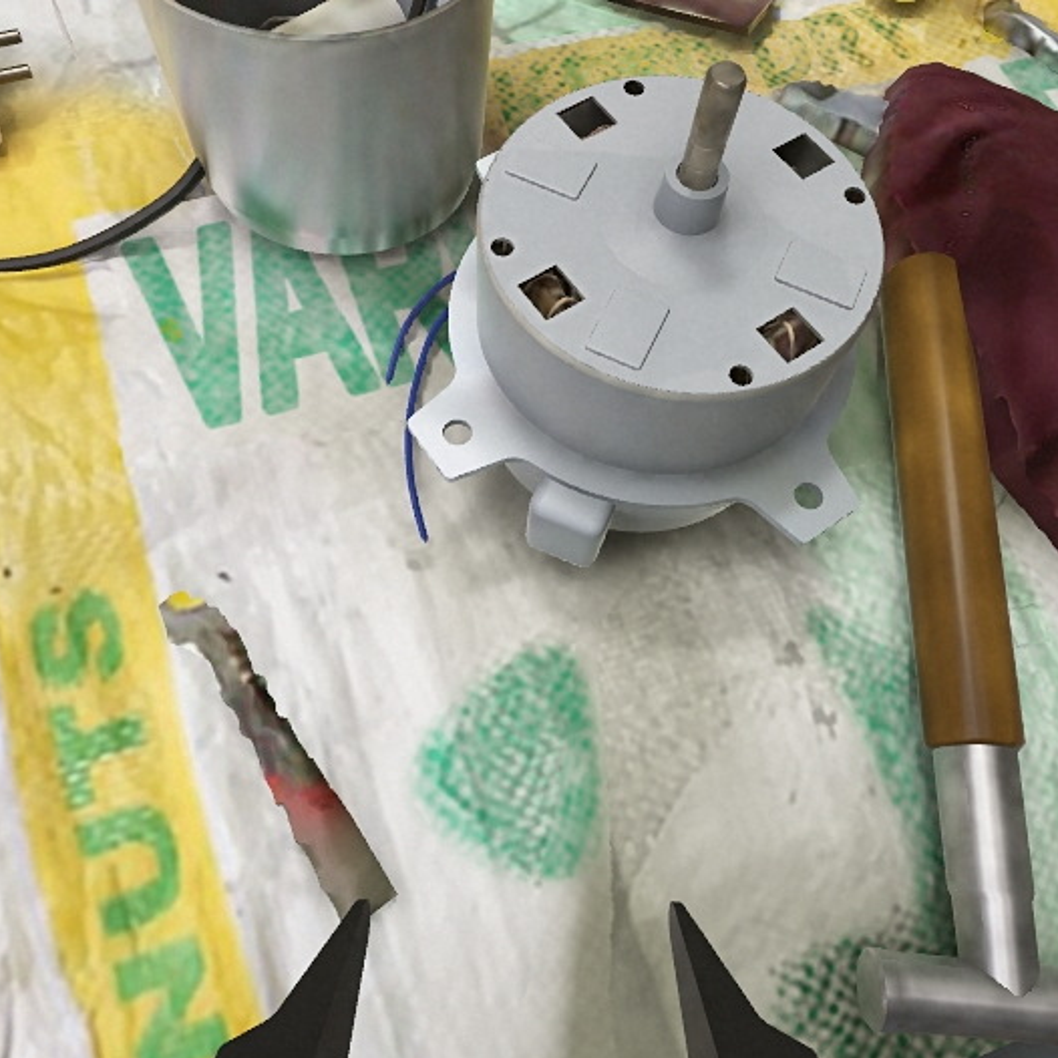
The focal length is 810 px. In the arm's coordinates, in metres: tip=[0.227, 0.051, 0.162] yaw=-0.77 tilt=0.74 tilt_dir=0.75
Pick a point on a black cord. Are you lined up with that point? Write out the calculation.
Black cord: pixel (81, 252)
Going straight down, the gripper lands at: (506, 896)
Offset right in the picture ≈ -0.150 m
Offset up in the picture ≈ 0.206 m
Picture right, in the arm's axes = (cos(yaw), sin(yaw)) = (cos(-0.77), sin(-0.77)) = (0.718, -0.696)
Picture up, in the arm's axes = (-sin(yaw), cos(yaw)) = (0.696, 0.718)
Move = offset right × picture right + offset up × picture up = -0.150 × (0.718, -0.696) + 0.206 × (0.696, 0.718) = (0.036, 0.252) m
Goal = tip + move = (0.227, 0.051) + (0.036, 0.252) = (0.263, 0.303) m
Distance to move = √(0.036² + 0.252²) = 0.255 m
Lined up (within 0.02 m)? 0.255 ≥ 0.02, so no
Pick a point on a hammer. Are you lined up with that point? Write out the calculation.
Hammer: pixel (920, 298)
Going straight down, the gripper lands at: (506, 896)
Offset right in the picture ≈ 0.135 m
Offset up in the picture ≈ 0.185 m
Picture right, in the arm's axes = (cos(yaw), sin(yaw)) = (cos(-0.77), sin(-0.77)) = (0.718, -0.696)
Picture up, in the arm's axes = (-sin(yaw), cos(yaw)) = (0.696, 0.718)
Move = offset right × picture right + offset up × picture up = 0.135 × (0.718, -0.696) + 0.185 × (0.696, 0.718) = (0.226, 0.039) m
Goal = tip + move = (0.227, 0.051) + (0.226, 0.039) = (0.453, 0.090) m
Distance to move = √(0.226² + 0.039²) = 0.229 m
Lined up (within 0.02 m)? 0.229 ≥ 0.02, so no
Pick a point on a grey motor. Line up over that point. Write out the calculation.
Grey motor: pixel (702, 314)
Going straight down, the gripper lands at: (506, 896)
Offset right in the picture ≈ 0.042 m
Offset up in the picture ≈ 0.129 m
Picture right, in the arm's axes = (cos(yaw), sin(yaw)) = (cos(-0.77), sin(-0.77)) = (0.718, -0.696)
Picture up, in the arm's axes = (-sin(yaw), cos(yaw)) = (0.696, 0.718)
Move = offset right × picture right + offset up × picture up = 0.042 × (0.718, -0.696) + 0.129 × (0.696, 0.718) = (0.120, 0.063) m
Goal = tip + move = (0.227, 0.051) + (0.120, 0.063) = (0.347, 0.114) m
Distance to move = √(0.120² + 0.063²) = 0.136 m
Lined up already (within 0.02 m)? 0.136 ≥ 0.02, so no
